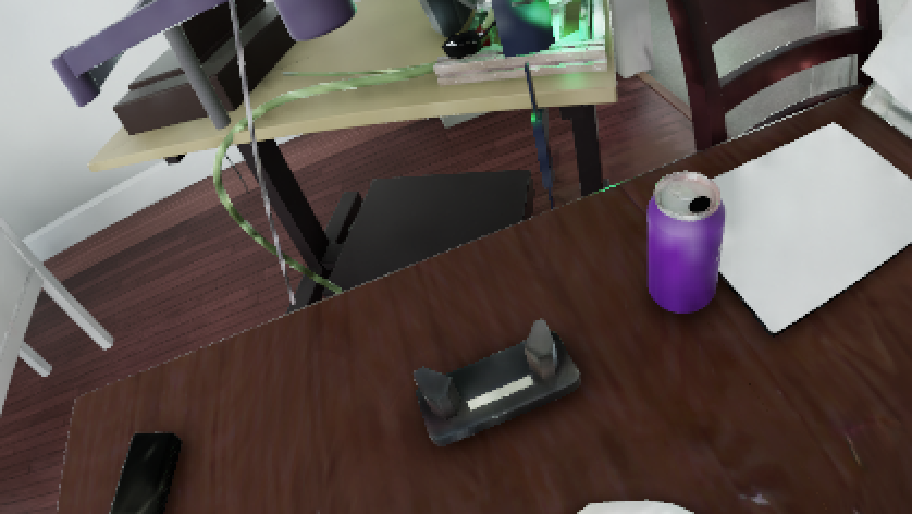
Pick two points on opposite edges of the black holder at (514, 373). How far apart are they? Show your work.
True span ≈ 13.6 cm
Edges: (421, 411), (567, 352)
Span in pixels = sqrt((567 - 421)^2 + (411 - 352)^2) = 157 px
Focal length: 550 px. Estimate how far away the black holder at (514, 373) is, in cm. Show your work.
Distance from the camera = focal length * true span / span in pixels = 550 * 13.6 / 157 = 47.6 cm
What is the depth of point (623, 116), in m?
1.956
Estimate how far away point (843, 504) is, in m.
0.300
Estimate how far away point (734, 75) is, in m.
0.606
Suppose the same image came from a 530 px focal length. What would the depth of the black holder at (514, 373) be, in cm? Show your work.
Distance from the camera = focal length * true span / span in pixels = 530 * 13.6 / 157 = 45.9 cm
